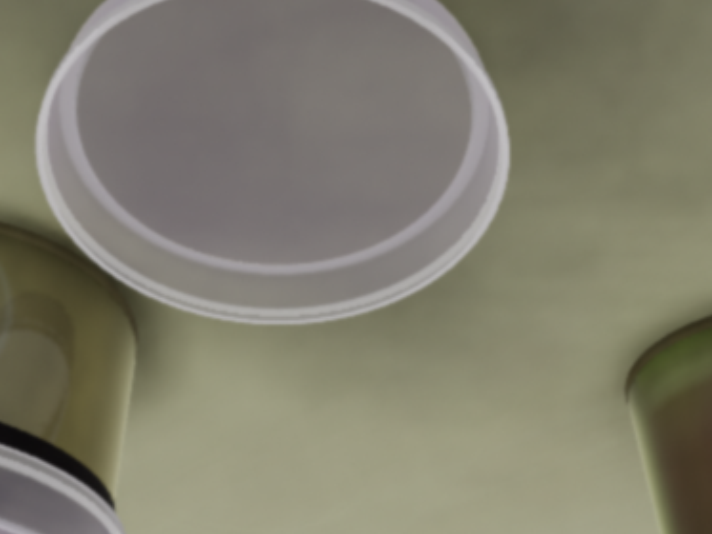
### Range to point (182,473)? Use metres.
0.278 metres.

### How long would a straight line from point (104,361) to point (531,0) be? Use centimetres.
11.0 centimetres.

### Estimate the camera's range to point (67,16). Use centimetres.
15.8 centimetres.

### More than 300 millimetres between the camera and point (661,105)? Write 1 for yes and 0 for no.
0

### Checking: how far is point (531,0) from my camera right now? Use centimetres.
16.1 centimetres.

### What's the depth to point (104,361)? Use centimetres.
19.8 centimetres.

